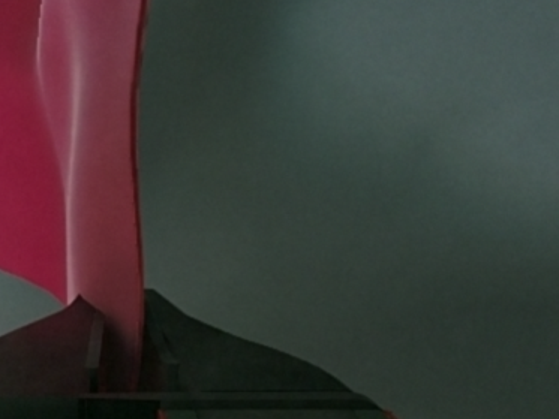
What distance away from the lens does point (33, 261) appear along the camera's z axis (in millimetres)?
271

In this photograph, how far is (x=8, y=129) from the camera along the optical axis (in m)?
0.266

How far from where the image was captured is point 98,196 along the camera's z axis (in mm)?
143

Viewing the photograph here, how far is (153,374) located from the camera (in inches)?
5.40

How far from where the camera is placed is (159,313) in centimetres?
15.8

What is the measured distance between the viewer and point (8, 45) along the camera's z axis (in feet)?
0.886

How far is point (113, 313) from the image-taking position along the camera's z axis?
14.2 centimetres

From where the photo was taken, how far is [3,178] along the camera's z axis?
0.272 m
